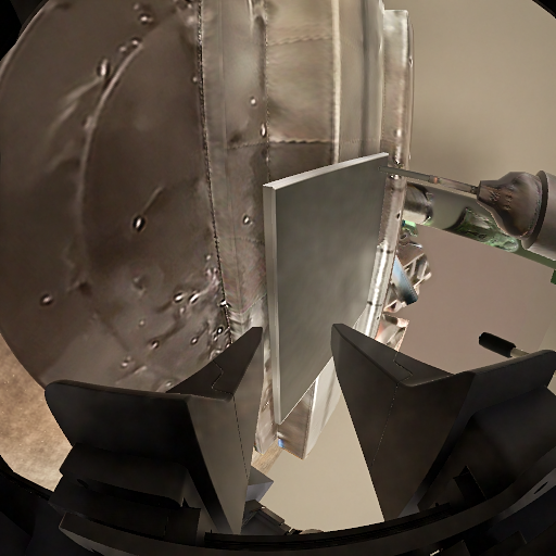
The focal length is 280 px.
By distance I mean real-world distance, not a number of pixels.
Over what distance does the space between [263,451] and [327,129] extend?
0.292m

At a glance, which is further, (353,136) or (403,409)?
(353,136)

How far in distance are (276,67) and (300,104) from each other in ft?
0.073

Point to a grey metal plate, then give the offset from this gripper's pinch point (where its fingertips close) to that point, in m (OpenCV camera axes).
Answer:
[332,262], offset (0.017, -0.031, 0.016)

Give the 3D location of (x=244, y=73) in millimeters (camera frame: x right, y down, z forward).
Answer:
(-14, -86, 94)

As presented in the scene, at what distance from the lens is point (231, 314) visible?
0.154m

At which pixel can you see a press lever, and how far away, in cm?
(504, 346), 25.2 cm

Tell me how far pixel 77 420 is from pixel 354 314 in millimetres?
182

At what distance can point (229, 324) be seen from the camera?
0.528 feet

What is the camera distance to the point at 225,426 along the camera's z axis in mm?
48

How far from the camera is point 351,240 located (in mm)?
137

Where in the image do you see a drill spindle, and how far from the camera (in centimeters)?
(530, 204), 8.6 centimeters

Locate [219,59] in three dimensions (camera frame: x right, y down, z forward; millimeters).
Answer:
(-22, -84, 82)

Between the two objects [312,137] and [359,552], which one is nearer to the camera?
[359,552]

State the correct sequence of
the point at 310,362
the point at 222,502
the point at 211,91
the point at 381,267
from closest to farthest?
the point at 222,502
the point at 211,91
the point at 310,362
the point at 381,267

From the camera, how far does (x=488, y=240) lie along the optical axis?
31.4 centimetres

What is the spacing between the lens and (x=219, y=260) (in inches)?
5.42

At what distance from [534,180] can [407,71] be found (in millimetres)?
96

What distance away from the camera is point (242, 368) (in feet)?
0.221

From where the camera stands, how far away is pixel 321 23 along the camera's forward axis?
0.078 meters
